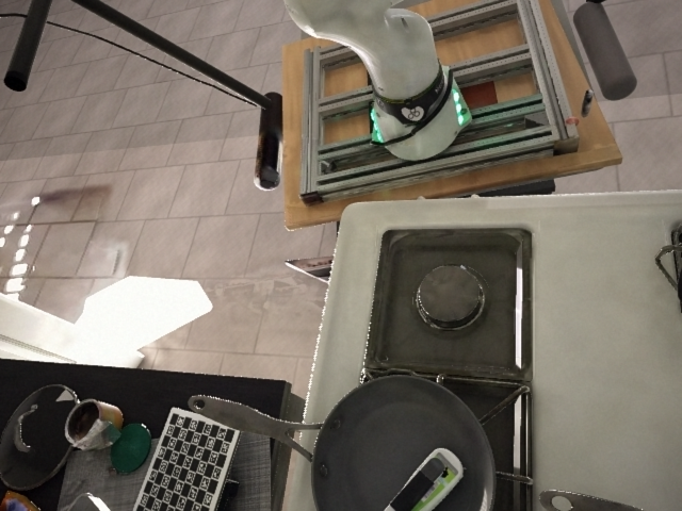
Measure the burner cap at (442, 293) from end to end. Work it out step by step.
Physical size ≈ 8.3 cm
Edge pixels: (419, 293), (479, 293)
Size in pixels = 479 - 419 = 60 px
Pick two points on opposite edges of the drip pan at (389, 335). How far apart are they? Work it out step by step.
Physical size ≈ 22.2 cm
Edge pixels: (372, 304), (532, 304)
Size in pixels = 532 - 372 = 160 px
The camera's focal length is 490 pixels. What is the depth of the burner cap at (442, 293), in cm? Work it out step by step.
Depth = focal length · physical size / size in pixels = 490 · 8.3 / 60 = 67.8 cm
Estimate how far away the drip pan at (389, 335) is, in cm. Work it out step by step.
Depth = focal length · physical size / size in pixels = 490 · 22.2 / 160 = 68.0 cm
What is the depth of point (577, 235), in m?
0.68
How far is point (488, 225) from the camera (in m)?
0.73
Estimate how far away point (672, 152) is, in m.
1.64
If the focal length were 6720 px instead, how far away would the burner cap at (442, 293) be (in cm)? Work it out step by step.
Depth = focal length · physical size / size in pixels = 6720 · 8.3 / 60 = 929.6 cm
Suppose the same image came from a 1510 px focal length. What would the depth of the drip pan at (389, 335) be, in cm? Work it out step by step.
Depth = focal length · physical size / size in pixels = 1510 · 22.2 / 160 = 209.5 cm
